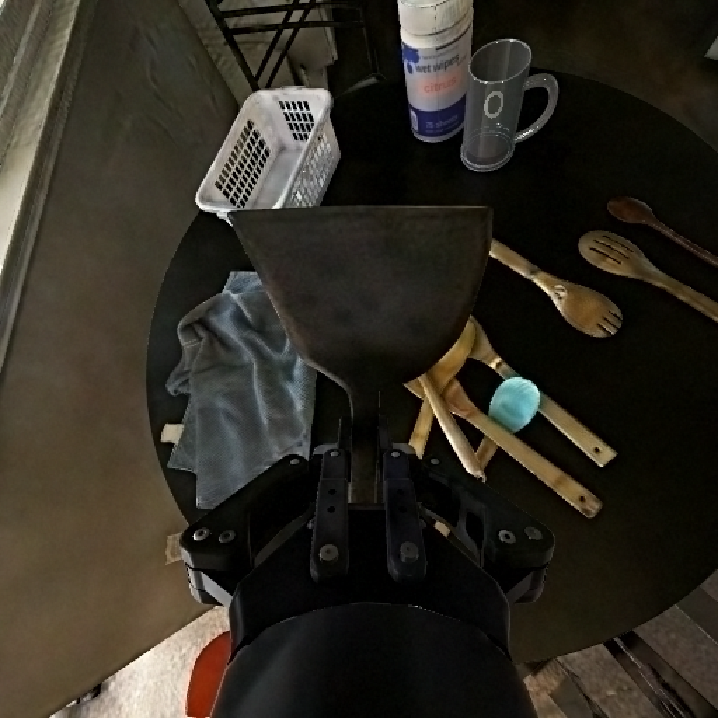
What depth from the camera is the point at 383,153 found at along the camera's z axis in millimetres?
655

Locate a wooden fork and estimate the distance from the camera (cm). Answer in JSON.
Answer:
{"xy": [578, 299], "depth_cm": 47.1}

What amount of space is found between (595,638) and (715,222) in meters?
0.584

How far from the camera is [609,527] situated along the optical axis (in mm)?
396

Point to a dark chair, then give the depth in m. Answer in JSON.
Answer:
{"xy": [220, 24], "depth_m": 0.876}

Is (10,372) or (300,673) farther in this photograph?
(10,372)

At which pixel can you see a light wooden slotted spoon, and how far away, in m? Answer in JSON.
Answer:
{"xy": [689, 296], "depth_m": 0.436}

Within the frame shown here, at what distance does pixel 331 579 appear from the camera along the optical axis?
95mm

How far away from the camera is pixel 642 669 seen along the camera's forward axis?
0.430m

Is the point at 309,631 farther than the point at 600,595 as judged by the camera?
No

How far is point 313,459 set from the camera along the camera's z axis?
0.525ft

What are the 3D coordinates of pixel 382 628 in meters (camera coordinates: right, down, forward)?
(0.005, 0.053, 0.062)

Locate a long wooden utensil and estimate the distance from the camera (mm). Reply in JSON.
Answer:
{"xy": [457, 404], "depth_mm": 469}

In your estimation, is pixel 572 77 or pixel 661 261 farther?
pixel 572 77

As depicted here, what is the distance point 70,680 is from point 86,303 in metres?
0.852

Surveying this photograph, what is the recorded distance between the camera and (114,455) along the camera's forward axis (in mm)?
845

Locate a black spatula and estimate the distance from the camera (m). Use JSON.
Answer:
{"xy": [323, 281], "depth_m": 0.120}

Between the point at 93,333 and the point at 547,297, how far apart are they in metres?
1.056

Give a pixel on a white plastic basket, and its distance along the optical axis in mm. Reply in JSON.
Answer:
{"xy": [286, 177], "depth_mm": 703}

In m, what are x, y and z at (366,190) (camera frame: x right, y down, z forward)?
(0.015, -0.339, 0.639)

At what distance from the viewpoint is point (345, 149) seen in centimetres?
68.4

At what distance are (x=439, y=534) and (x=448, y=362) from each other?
39.5cm

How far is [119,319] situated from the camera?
92.6 cm
